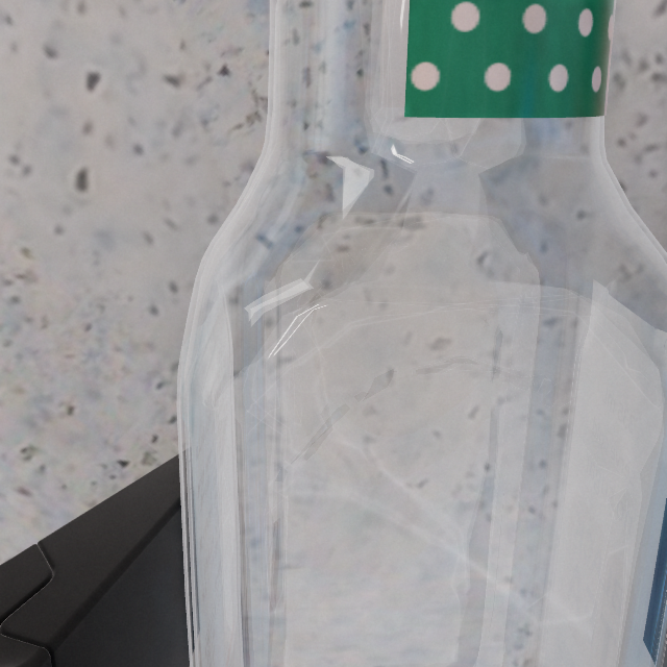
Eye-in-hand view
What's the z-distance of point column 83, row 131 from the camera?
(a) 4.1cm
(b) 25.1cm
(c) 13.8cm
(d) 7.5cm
c
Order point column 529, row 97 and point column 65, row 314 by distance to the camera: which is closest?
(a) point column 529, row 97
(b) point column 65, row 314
a
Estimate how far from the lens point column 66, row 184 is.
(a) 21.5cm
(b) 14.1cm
b
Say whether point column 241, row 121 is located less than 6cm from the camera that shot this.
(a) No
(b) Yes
a
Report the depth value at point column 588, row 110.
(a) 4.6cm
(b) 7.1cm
b
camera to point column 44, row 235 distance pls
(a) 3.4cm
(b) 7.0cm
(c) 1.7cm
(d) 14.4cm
d
